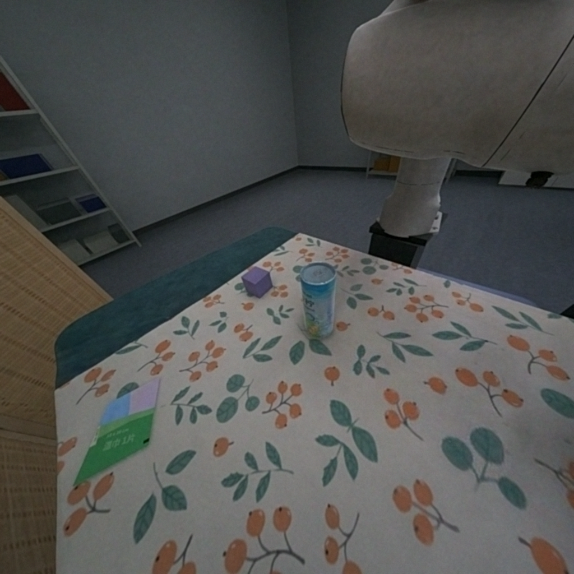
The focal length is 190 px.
Query: Which sits further from the lens, the blue drink can at column 314, row 305 or the purple cube at column 255, row 276? Answer in JSON.
Result: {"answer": "purple cube"}
Query: Checking: how far is point column 294, row 449 from point column 566, row 92 in m? Roughly is fine. Answer in JSON.
Result: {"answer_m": 0.38}
Query: Estimate the camera's range to the flat packet at column 123, row 439. (in m) Roughly is fine. Answer in JSON.
Result: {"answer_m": 0.28}
Query: Depth reading at point column 359, row 455 in m? Roughly is fine. Answer in JSON.
Result: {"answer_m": 0.24}
Query: From where this photo was taken, how far away is point column 294, row 449 in m? Roughly is fine. Answer in JSON.
Result: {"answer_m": 0.25}
Query: For this image, is the camera closer to point column 129, row 450 or not, when compared with point column 566, row 92? Answer in JSON.
Result: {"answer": false}
Query: the depth at point column 390, row 151 in m? Roughly is fine. Answer in JSON.
Result: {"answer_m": 0.17}
